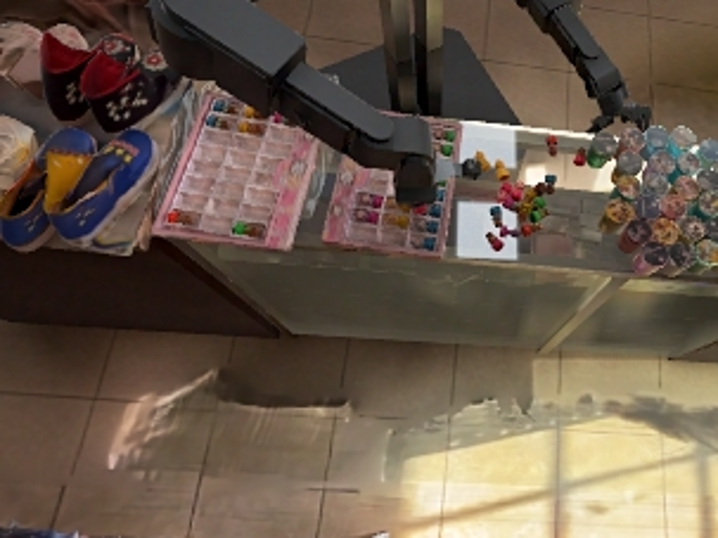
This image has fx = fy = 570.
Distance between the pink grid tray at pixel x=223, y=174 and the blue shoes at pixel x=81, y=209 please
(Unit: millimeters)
214

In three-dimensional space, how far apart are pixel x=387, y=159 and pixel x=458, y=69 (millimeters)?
1292

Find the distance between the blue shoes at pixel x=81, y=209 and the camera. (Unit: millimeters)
1023

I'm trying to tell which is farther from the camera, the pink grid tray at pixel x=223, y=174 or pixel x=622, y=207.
pink grid tray at pixel x=223, y=174

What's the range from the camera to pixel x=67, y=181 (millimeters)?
1033

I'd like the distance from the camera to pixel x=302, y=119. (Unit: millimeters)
803

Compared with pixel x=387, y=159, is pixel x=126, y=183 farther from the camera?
Yes

